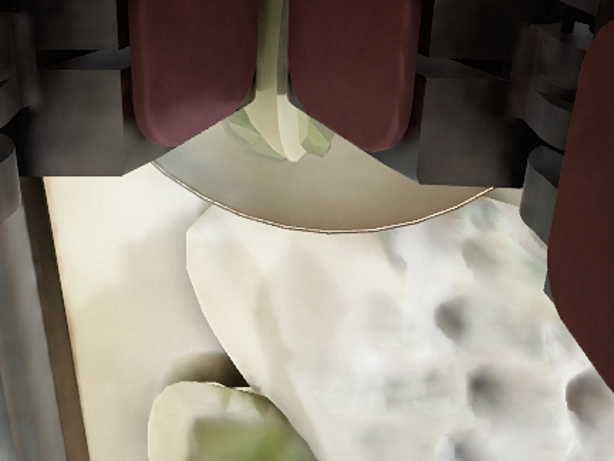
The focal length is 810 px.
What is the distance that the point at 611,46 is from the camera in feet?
0.224

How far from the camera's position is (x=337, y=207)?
7.93 inches

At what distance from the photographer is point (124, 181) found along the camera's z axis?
13.92 inches

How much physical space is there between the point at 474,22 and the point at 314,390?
24.5 cm

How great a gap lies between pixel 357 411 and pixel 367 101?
22.1cm

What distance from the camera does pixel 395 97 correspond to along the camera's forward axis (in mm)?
106

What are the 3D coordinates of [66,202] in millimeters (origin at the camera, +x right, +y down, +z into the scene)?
(-107, -12, 353)

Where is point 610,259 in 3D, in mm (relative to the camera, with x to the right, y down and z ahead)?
(26, 2, 70)

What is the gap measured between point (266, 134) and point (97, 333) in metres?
0.243

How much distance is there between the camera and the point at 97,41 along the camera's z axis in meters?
0.100

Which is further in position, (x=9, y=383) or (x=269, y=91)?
(x=9, y=383)

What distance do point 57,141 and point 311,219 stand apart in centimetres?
9.0

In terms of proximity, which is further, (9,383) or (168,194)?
(9,383)

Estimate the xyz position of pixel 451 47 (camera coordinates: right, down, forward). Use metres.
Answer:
(0.018, -0.023, 0.102)

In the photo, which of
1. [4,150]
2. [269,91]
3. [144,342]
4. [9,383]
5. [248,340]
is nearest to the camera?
[4,150]

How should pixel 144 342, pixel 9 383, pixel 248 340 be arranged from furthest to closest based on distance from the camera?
1. pixel 9 383
2. pixel 144 342
3. pixel 248 340

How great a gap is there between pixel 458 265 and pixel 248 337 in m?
0.094

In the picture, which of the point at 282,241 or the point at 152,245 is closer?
the point at 282,241

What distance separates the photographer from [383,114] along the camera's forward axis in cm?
11.0

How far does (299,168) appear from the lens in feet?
0.792

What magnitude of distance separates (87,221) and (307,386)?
0.397 ft

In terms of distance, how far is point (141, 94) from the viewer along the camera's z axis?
0.345 feet

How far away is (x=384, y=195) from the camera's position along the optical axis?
20.7 centimetres
